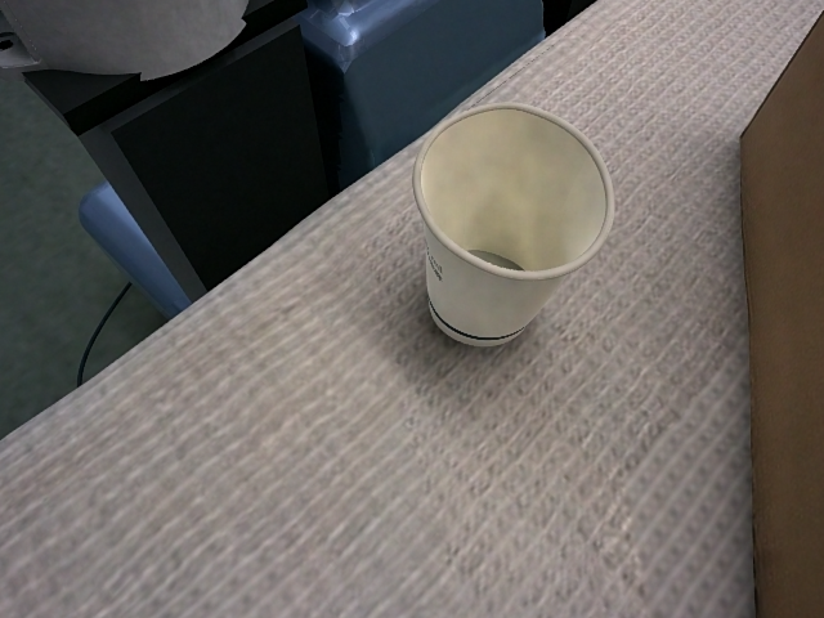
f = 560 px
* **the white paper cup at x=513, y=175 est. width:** 66 mm
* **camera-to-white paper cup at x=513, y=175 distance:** 238 mm
